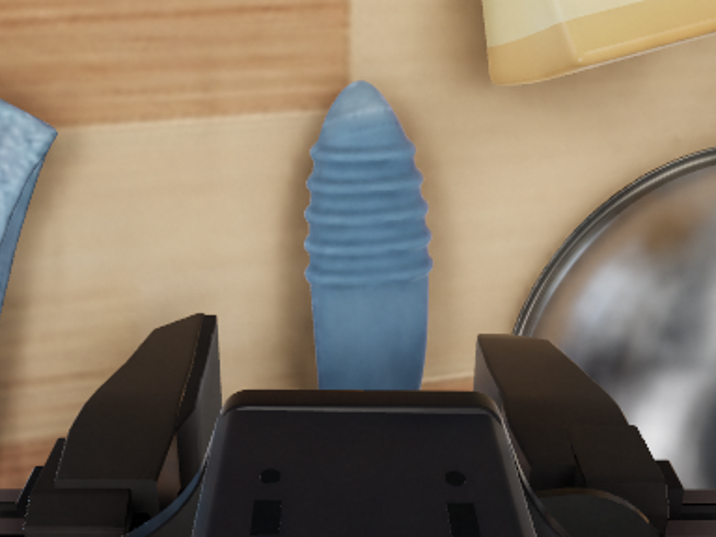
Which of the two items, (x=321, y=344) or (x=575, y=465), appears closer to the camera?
(x=575, y=465)

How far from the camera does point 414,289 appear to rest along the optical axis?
0.167 metres

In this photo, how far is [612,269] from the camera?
0.180 m

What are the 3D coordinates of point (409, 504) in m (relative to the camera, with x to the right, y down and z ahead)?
(0.004, 0.019, 0.077)

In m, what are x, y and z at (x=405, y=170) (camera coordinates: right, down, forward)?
(0.008, -0.017, 0.162)

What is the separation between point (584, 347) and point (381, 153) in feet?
0.186

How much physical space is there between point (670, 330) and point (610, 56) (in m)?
0.059

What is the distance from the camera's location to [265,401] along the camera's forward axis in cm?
9.0

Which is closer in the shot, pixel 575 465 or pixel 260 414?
pixel 260 414

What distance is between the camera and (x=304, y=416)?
89 mm

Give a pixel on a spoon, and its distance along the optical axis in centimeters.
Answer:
(349, 194), 15.8 centimeters

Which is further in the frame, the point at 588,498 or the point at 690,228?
the point at 690,228

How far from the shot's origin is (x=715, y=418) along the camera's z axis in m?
0.178

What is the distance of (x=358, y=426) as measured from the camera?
0.087m

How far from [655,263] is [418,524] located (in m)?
0.115

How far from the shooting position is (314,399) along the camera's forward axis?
9.0cm

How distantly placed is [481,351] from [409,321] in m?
0.021

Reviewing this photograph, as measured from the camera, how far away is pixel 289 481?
0.260 ft
